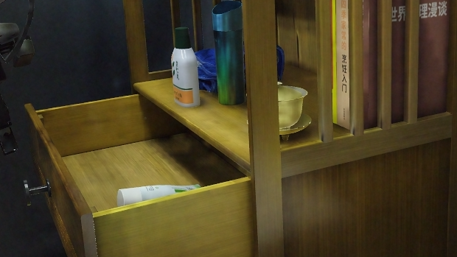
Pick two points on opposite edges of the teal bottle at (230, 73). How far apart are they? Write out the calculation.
Real size ≈ 14.6 cm
Endpoints: (228, 31), (233, 105)
Size in pixels = √((233 − 228)² + (105 − 31)²) = 74 px
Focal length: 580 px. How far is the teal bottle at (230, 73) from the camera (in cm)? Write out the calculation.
Distance = focal length × real size ÷ size in pixels = 580 × 14.6 ÷ 74 = 114.4 cm
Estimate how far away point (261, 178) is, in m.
0.819
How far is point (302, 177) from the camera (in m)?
0.852
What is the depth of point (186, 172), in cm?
117.3
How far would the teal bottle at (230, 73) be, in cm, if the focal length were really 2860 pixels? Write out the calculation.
Distance = focal length × real size ÷ size in pixels = 2860 × 14.6 ÷ 74 = 564.3 cm
